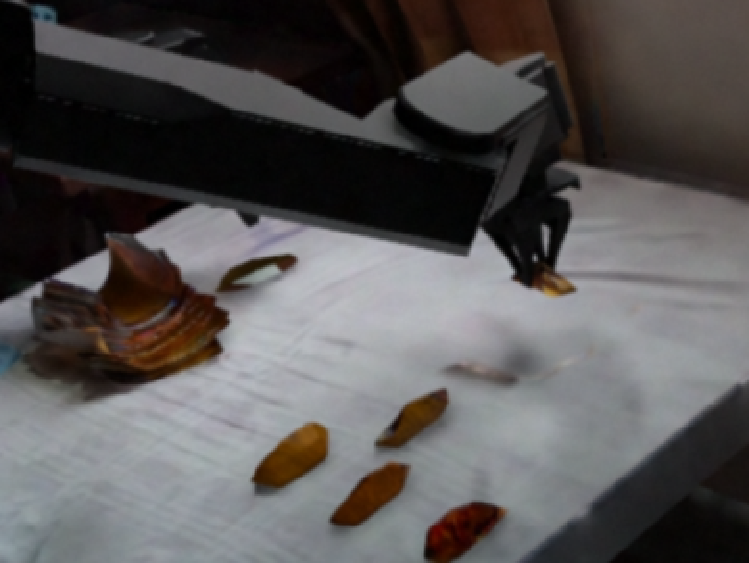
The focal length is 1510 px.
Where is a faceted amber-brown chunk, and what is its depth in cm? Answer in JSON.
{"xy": [314, 439], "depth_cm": 137.9}
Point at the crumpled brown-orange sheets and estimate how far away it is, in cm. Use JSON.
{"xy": [127, 300], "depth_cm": 166.8}
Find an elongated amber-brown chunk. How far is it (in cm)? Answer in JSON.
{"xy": [469, 527], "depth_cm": 123.6}
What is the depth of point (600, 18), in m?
1.869
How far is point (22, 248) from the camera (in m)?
2.322
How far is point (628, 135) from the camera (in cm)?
193.5
